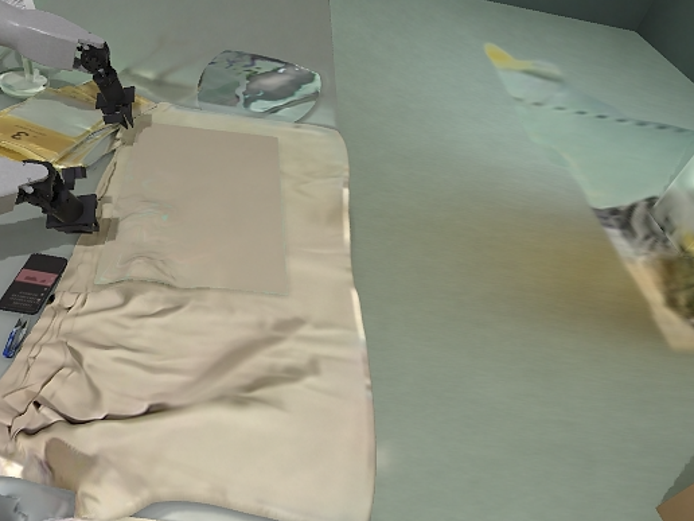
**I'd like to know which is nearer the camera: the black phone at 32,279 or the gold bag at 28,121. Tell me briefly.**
The black phone, I think.

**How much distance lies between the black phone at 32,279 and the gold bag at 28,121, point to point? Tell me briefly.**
It's about 0.59 m.

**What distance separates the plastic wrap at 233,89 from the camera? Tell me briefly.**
I'd say 1.89 m.

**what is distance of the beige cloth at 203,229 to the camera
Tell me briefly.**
Roughly 1.30 m.

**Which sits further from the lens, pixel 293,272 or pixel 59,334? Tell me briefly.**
Farther: pixel 293,272

